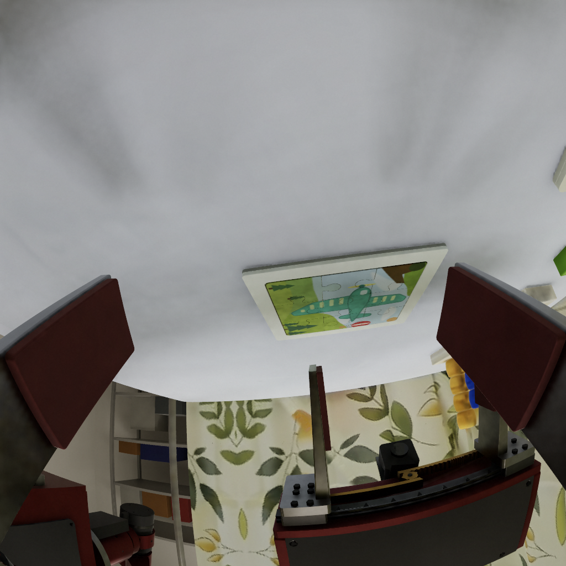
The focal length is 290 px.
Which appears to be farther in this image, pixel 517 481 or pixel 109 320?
pixel 517 481

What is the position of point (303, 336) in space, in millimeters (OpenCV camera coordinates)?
(16, 43, 227)

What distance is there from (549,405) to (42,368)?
0.095 m

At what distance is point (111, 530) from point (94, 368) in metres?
0.608

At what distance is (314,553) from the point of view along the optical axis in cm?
10.6

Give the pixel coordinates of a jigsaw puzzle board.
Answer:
(337, 265)

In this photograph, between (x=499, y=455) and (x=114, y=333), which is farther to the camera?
(x=499, y=455)

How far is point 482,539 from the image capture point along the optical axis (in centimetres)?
9.4

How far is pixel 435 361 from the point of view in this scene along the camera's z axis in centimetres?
36.4

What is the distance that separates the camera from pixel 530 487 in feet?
0.313

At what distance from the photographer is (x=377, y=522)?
0.106 metres

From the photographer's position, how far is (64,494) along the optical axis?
0.254 m

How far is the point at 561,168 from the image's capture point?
78 mm

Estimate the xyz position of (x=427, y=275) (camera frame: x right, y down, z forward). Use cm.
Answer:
(8.3, -0.4, 15.2)

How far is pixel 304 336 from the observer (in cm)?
22.6

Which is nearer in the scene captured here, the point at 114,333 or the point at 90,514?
the point at 114,333

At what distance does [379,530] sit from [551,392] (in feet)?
0.419

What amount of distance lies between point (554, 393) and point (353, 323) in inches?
6.91
